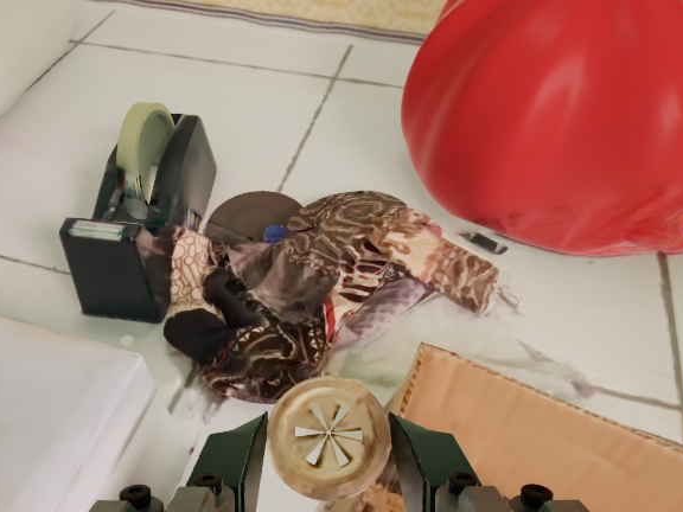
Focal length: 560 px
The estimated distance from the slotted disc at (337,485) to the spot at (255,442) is 3.5 centimeters.
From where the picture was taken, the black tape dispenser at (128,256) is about 34.7 centimeters away.
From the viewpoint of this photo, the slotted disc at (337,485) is 15.9 centimeters away.
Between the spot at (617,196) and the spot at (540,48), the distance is 10.7 centimeters.
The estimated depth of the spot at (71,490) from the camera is 20.5 centimeters.
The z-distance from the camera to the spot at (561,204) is 39.0 centimeters.
